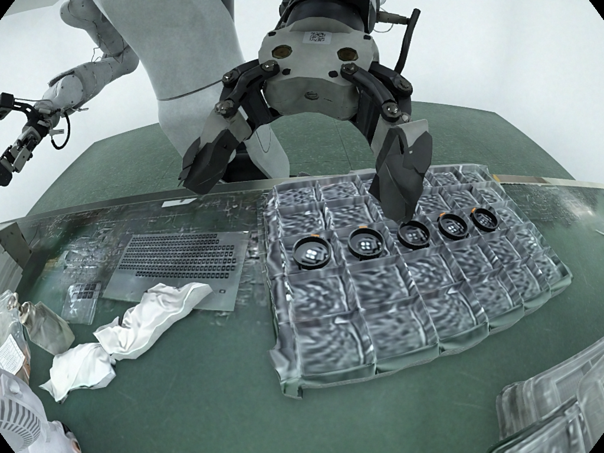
Comparing the white cloth located at (x=66, y=373) and the black round shallow cup located at (x=484, y=221), the more distant object is the black round shallow cup.
Given the point at (x=340, y=382) and the point at (x=141, y=306), the farther one from the lens is the point at (x=141, y=306).
Comparing the point at (x=527, y=246) and the point at (x=386, y=216), the smaller distance from the camera belongs to the point at (x=386, y=216).
In this image, the depth of the point at (x=147, y=280) is roughly 12.3 inches.
In this image, the depth of the point at (x=285, y=318) is roughly 9.5 inches.
The point at (x=434, y=345) has a depth from the camera of 8.0 inches.
A string stretched from the white cloth located at (x=66, y=373) to the black round shallow cup located at (x=484, y=221) would measure 25.7 inches.
